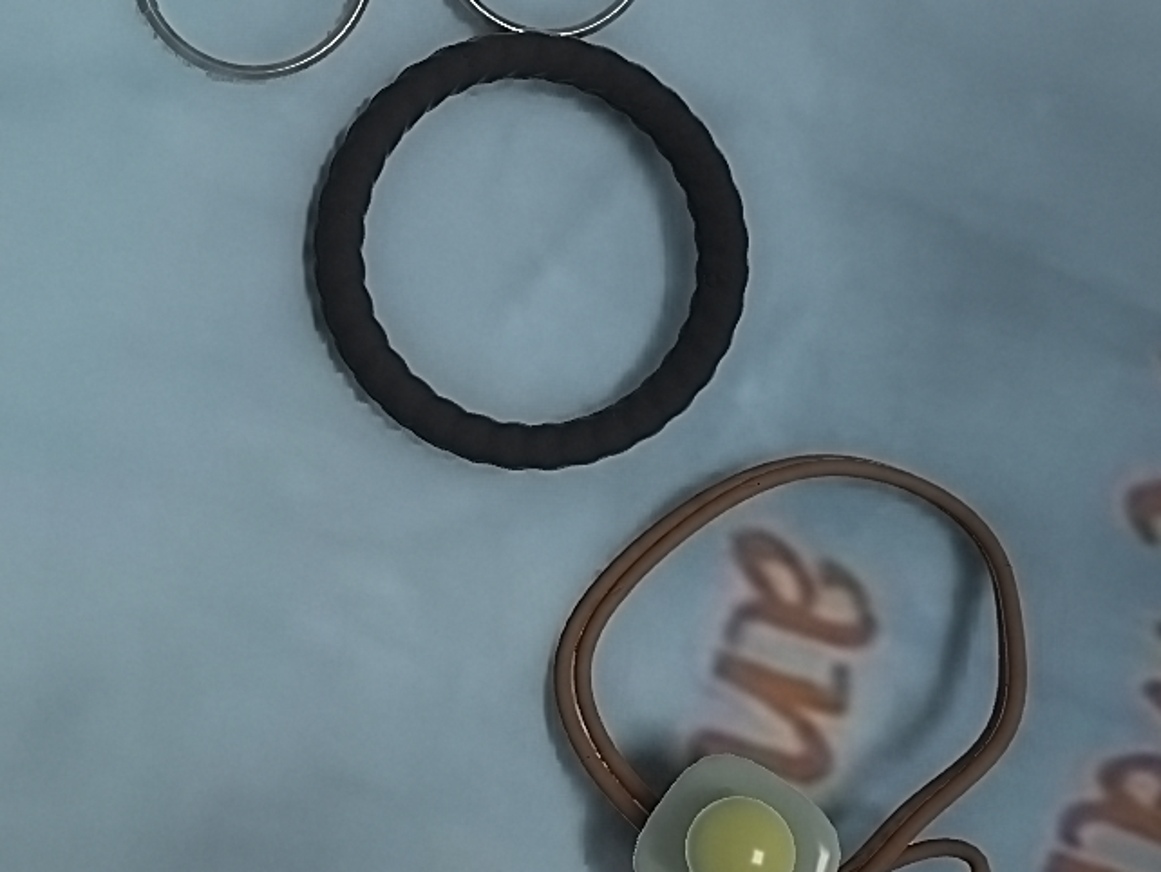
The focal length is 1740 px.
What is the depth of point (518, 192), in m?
0.226
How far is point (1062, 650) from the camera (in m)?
0.220
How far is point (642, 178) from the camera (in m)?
0.230
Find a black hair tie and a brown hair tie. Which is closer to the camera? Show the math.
Black hair tie: pixel (413, 407), depth ≈ 21.2 cm
Brown hair tie: pixel (729, 860), depth ≈ 18.9 cm
Comparison: 18.9 < 21.2
Answer: brown hair tie
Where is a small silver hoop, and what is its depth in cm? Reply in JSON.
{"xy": [604, 18], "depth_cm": 22.1}
